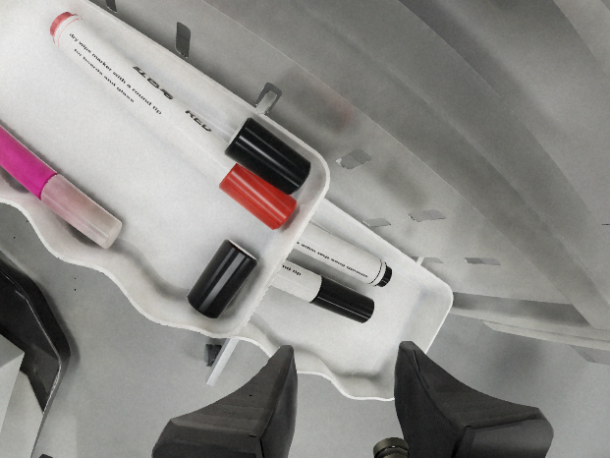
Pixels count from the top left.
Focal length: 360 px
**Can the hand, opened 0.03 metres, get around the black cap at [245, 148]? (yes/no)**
Yes.

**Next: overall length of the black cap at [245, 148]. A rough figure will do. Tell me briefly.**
Roughly 0.03 metres.

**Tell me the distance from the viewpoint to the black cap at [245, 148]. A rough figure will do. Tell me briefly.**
0.12 metres from the camera.

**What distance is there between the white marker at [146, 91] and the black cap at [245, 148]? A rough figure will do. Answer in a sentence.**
It comes to 0.05 metres.

